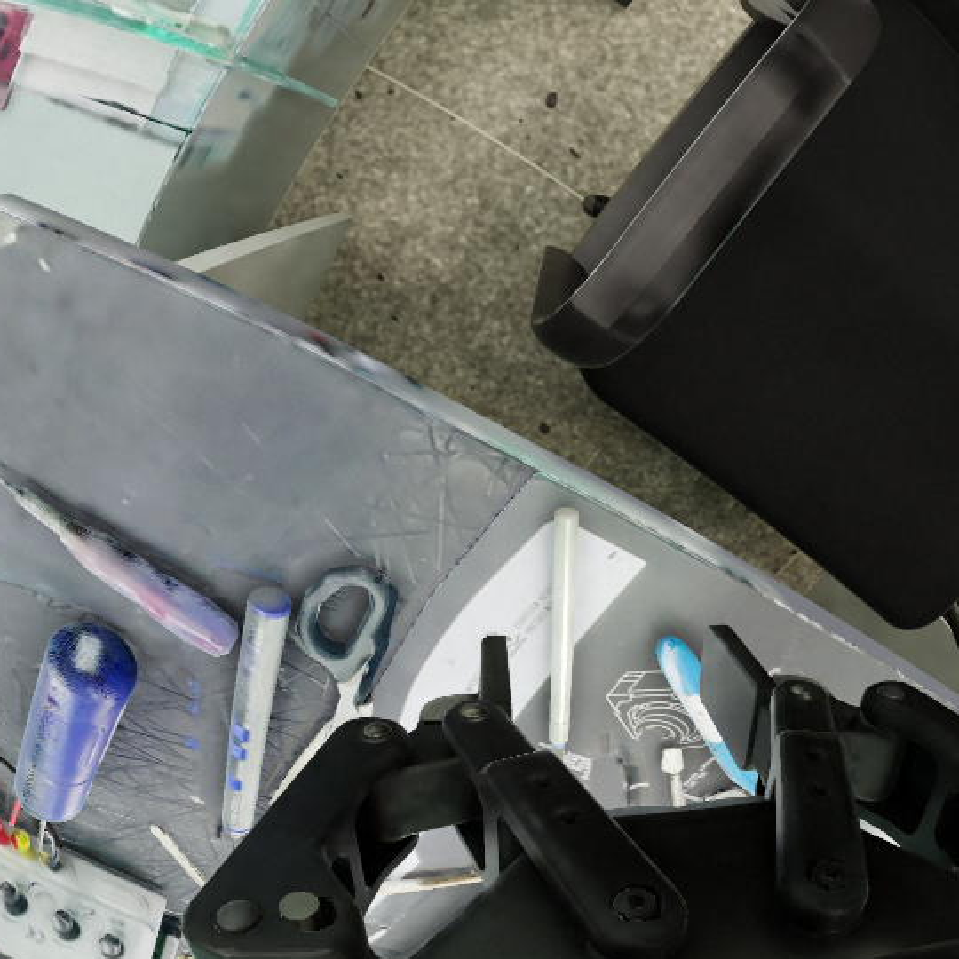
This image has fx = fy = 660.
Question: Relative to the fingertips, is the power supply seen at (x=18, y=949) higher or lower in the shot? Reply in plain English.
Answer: The power supply seen at (x=18, y=949) is lower in the shot.

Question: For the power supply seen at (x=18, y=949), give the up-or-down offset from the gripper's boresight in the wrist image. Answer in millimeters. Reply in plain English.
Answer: 231 millimetres down in the tool frame.

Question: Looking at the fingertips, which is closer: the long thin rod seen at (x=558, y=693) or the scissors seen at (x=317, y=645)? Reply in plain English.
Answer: That's the long thin rod.

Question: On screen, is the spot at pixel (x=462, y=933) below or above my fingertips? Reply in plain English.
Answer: The spot at pixel (x=462, y=933) appears below the fingertips in the image.

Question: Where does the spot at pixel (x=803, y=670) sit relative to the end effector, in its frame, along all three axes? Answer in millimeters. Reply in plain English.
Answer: Approximately 104 millimetres to the right, 47 millimetres down and 80 millimetres forward.

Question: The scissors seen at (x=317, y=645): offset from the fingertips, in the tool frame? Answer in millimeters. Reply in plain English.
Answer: The TCP reaches the scissors seen at (x=317, y=645) after a tool-frame translation of 95 millimetres to the left, 27 millimetres down and 65 millimetres forward.

